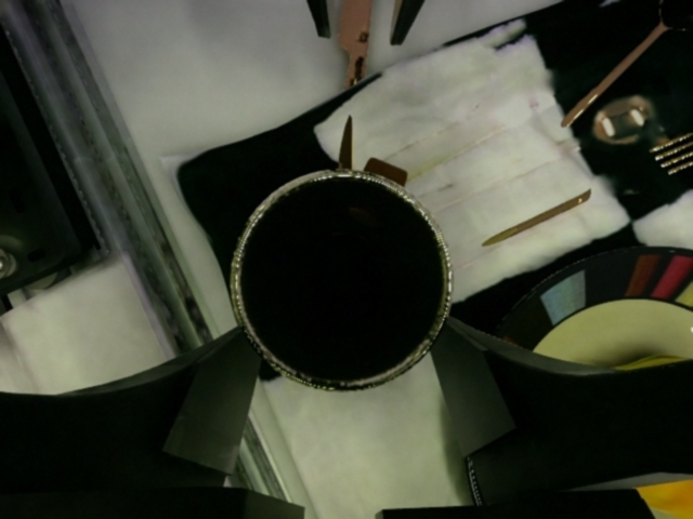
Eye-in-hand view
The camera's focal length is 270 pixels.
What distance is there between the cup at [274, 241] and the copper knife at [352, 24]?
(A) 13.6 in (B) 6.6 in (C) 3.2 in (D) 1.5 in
(B) 6.6 in
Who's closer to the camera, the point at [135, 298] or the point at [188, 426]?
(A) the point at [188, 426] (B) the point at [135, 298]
(A) the point at [188, 426]
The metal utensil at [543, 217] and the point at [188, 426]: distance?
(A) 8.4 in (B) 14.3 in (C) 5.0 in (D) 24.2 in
(A) 8.4 in
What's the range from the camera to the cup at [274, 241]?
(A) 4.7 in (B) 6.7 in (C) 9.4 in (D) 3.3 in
(A) 4.7 in
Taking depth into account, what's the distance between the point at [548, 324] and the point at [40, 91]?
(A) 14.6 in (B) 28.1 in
(A) 14.6 in
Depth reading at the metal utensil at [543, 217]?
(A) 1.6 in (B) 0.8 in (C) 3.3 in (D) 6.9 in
(D) 6.9 in
